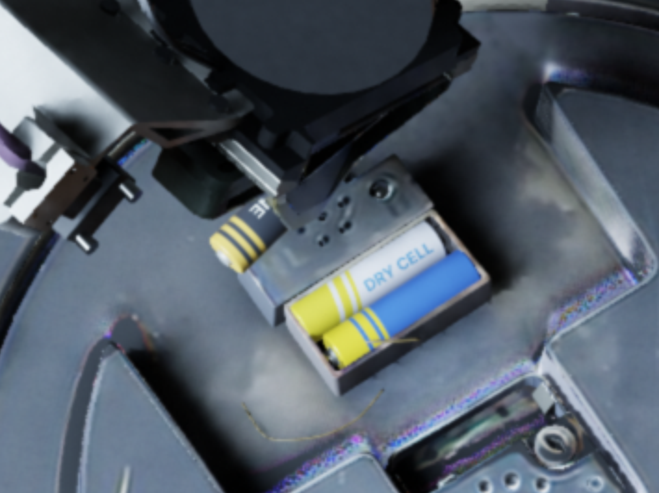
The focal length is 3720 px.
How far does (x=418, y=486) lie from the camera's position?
3.571ft

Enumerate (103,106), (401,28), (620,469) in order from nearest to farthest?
(401,28), (103,106), (620,469)

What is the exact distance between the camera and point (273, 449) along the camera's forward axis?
3.598ft

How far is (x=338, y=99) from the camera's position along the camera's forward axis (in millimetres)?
951

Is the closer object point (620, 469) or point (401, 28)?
point (401, 28)

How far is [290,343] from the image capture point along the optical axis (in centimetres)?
110.9

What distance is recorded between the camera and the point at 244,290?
1.116m

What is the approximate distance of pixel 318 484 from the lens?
3.512 feet

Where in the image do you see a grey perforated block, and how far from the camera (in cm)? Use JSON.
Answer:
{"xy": [283, 278], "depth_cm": 110.0}

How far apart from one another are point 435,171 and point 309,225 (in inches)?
1.85

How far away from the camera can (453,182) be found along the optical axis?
44.36 inches

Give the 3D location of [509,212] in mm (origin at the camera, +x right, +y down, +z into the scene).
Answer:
(54, -10, 1122)

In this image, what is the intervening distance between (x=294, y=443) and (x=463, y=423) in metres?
0.050

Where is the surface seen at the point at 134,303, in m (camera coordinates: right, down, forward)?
(-0.059, 0.017, 1.115)

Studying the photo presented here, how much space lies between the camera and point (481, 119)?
113.4 cm

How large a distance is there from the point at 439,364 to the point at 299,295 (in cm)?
4.7

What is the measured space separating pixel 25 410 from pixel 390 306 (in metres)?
0.113

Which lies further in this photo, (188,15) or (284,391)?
(284,391)
